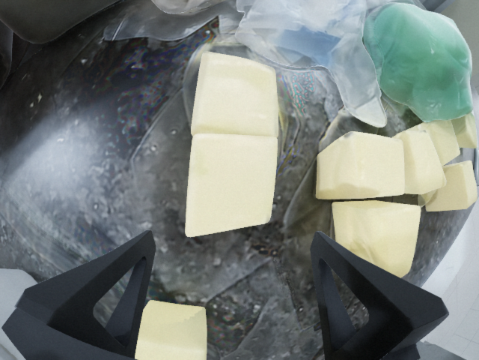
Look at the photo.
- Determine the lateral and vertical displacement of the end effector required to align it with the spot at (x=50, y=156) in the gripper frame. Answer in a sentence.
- To center the spot at (x=50, y=156) on the tool axis, the gripper moves 23.9 cm left and 1.0 cm up.
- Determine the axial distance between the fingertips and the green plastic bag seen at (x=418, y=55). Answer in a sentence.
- Along the tool axis, the green plastic bag seen at (x=418, y=55) sits beyond the tool tip by 13.7 cm.
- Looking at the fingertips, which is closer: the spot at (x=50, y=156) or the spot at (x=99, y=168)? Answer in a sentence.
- If you compare the spot at (x=50, y=156) and the spot at (x=99, y=168), the one nearest the gripper jaws is the spot at (x=99, y=168).
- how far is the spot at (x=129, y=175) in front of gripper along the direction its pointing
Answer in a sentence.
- Measured along the approach axis, the fingertips are short of the spot at (x=129, y=175) by 11.4 cm.
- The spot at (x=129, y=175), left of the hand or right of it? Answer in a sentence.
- Relative to the end effector, the spot at (x=129, y=175) falls on the left.
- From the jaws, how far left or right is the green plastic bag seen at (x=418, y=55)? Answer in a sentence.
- Measured left/right from the fingertips, the green plastic bag seen at (x=418, y=55) sits 21.5 cm right.
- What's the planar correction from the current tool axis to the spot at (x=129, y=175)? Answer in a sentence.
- The sideways and vertical offset from the gripper's axis to the spot at (x=129, y=175) is 11.9 cm left and 1.9 cm down.
